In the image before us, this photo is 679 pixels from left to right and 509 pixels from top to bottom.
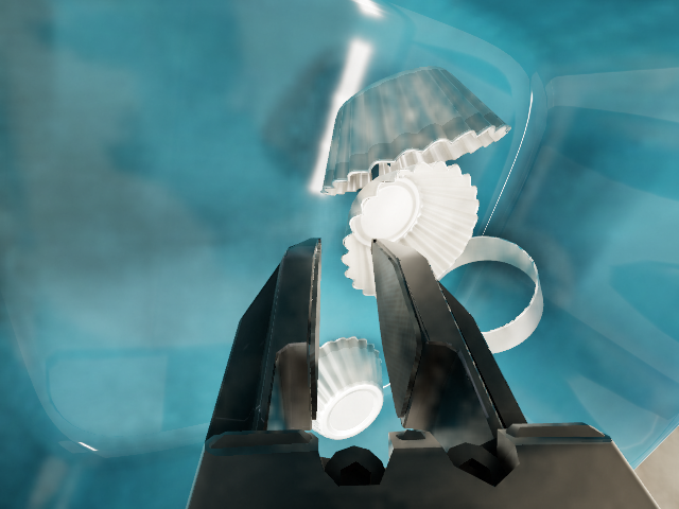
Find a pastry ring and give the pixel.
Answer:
(524,262)

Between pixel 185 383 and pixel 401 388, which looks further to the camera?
pixel 185 383

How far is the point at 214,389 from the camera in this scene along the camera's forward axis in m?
0.141

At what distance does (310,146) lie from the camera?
0.104 m

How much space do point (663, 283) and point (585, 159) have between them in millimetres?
54

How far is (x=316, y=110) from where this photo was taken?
0.099 meters

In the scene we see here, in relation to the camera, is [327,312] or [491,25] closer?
[491,25]

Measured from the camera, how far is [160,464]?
0.456 ft

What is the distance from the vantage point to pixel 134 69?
78 mm

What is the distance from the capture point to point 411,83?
0.248 feet

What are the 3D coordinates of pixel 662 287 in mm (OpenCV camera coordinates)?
(119, 12, 120)

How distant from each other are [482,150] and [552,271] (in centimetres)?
6.3

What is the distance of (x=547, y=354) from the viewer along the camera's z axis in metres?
0.151

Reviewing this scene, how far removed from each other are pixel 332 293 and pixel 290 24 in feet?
0.309

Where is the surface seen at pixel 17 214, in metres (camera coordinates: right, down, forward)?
(-0.082, -0.010, 0.084)

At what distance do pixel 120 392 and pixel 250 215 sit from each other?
0.086 metres

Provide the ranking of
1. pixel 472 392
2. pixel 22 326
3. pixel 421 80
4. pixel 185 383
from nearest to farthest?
pixel 472 392 → pixel 421 80 → pixel 22 326 → pixel 185 383

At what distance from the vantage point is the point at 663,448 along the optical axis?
0.175 m
